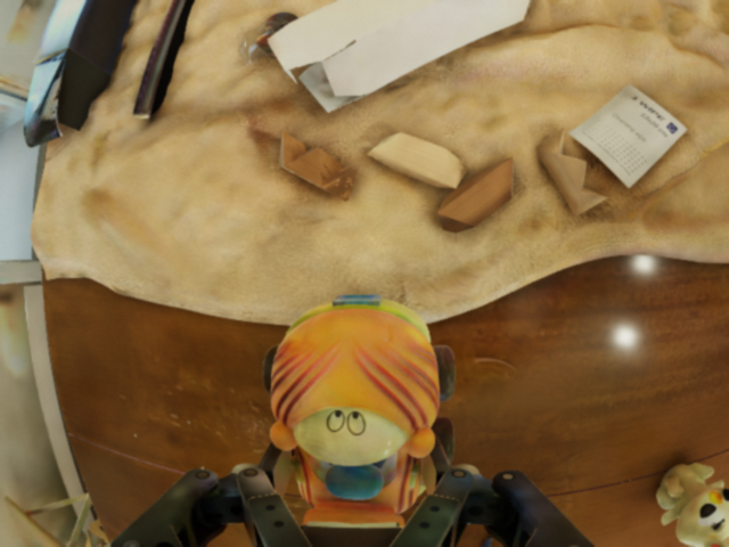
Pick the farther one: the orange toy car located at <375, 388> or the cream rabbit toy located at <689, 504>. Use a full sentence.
Of the orange toy car located at <375, 388> and the cream rabbit toy located at <689, 504>, the more distant from the viewpoint is the cream rabbit toy.
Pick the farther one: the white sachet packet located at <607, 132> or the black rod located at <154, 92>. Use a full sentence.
Of the white sachet packet located at <607, 132> and the black rod located at <154, 92>, the more distant from the viewpoint is the black rod.
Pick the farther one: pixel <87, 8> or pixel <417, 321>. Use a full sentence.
Of pixel <87, 8> and pixel <417, 321>, the more distant from the viewpoint is pixel <87, 8>.
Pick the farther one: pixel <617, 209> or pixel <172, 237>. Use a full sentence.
Of pixel <617, 209> and pixel <172, 237>, the more distant from the viewpoint is pixel <172, 237>.
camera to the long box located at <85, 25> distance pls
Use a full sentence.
The distance between the lens and the long box located at <85, 25> is 21.7cm.
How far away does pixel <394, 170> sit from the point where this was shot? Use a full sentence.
Along the camera's viewing axis, pixel <394, 170> is 24.2cm out.
